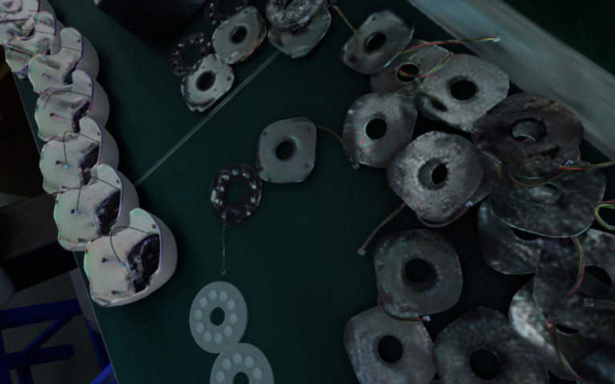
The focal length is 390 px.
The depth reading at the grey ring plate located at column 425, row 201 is 27 cm.
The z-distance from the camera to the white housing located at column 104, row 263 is 37 cm.
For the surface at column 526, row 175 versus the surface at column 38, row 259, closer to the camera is the surface at column 526, row 175.
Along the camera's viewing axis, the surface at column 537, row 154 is 25 cm out.
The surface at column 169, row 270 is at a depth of 33 cm.
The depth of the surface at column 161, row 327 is 35 cm.
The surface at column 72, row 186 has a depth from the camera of 43 cm.
